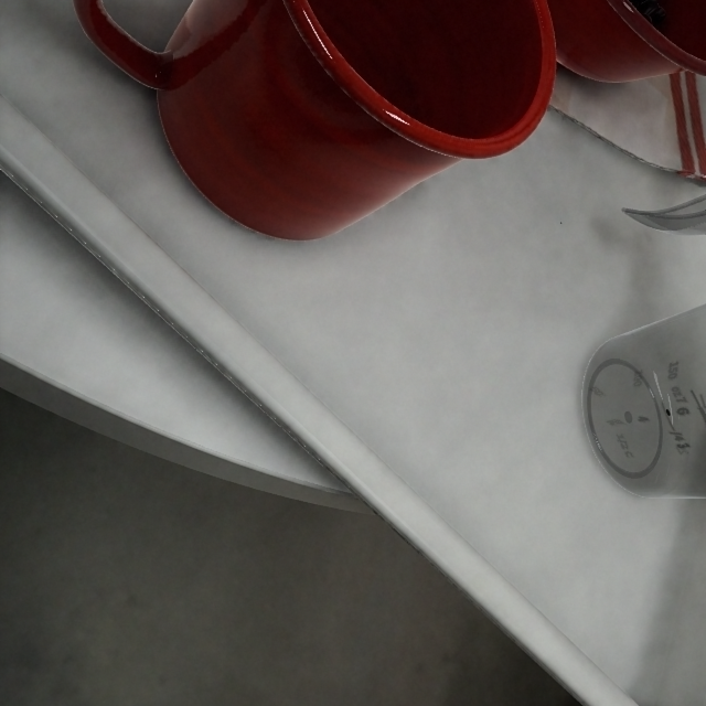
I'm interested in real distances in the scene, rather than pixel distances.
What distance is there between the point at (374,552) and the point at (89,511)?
They're about 16.8 inches apart.
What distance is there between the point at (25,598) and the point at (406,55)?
They're about 31.1 inches apart.
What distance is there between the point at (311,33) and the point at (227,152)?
They're about 2.1 inches apart.
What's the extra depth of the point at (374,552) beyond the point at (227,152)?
Close to 35.7 inches.
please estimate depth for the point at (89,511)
Somewhere near 34.7 inches.
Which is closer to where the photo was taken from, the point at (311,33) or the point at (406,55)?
The closer one is the point at (311,33).
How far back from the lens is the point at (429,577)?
I'd estimate 45.3 inches.
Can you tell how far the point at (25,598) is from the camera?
Estimated at 32.3 inches.
